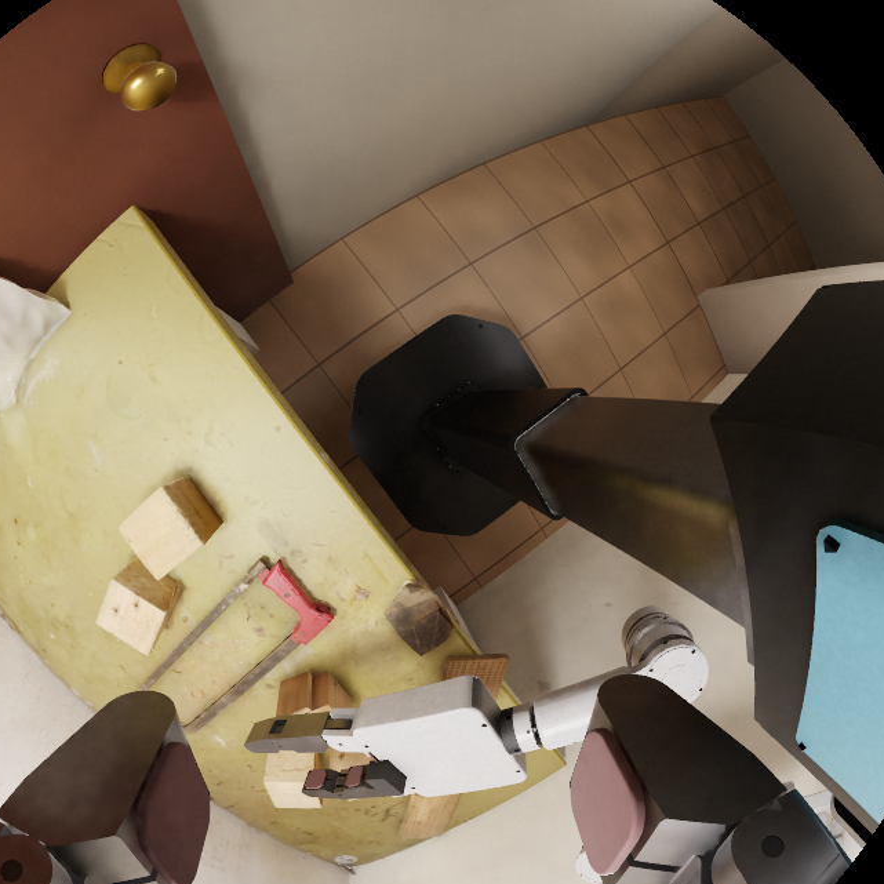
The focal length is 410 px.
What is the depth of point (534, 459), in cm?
47.2
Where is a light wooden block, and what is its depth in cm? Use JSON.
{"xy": [127, 613], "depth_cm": 42.0}
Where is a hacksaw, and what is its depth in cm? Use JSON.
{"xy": [302, 632], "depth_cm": 50.0}
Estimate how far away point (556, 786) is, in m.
0.633
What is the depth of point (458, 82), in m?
0.525
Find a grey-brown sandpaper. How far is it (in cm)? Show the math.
Location: (433, 619)
Endpoints: (398, 634), (439, 599)
Size in pixels = sqrt((439 - 398)^2 + (634 - 599)^2) = 54 px
True size: about 7.4 cm
Distance = focal length * true size / size in pixels = 410 * 7.4 / 54 = 56.2 cm
